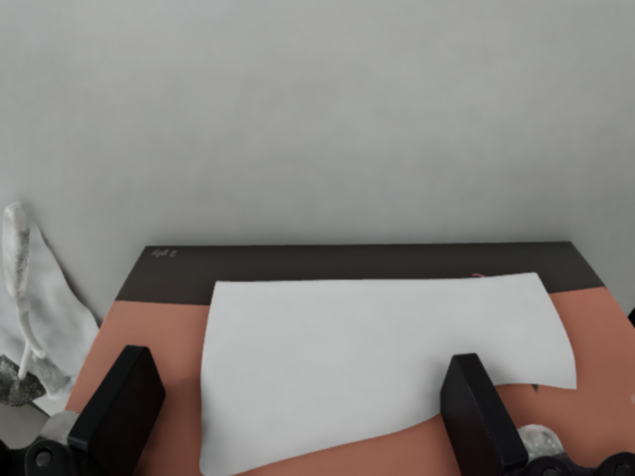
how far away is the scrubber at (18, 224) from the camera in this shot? approximately 0.124 m
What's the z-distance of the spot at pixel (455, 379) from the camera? approximately 0.076 m
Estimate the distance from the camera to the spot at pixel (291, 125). approximately 0.117 m
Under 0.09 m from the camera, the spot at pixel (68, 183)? no
